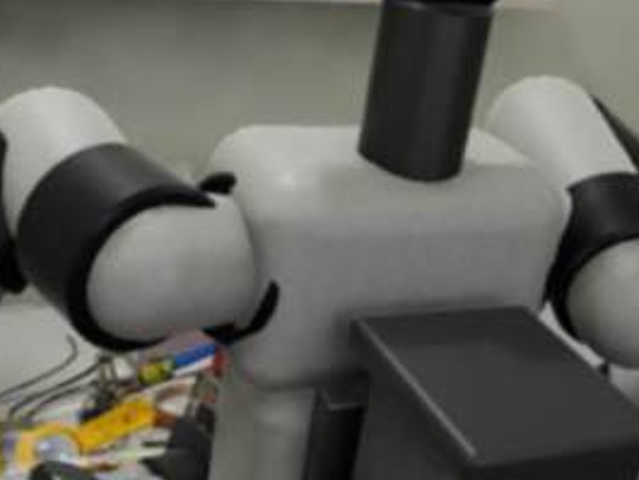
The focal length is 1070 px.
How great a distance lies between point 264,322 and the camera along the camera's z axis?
1.856 feet

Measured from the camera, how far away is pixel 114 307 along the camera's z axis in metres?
0.522

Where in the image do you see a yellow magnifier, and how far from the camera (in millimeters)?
[47, 445], 1204 millimeters

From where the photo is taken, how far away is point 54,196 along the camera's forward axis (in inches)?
21.17

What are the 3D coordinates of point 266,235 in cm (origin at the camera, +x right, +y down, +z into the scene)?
(-2.7, -0.3, 54.9)

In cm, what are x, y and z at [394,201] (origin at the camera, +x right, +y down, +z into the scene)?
(4.0, -2.0, 56.5)

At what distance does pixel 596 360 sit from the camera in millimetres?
1681

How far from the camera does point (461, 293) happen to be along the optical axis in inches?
23.71

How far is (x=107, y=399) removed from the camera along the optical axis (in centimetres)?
131.6

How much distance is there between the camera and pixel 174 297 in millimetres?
525

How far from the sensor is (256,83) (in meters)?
1.618
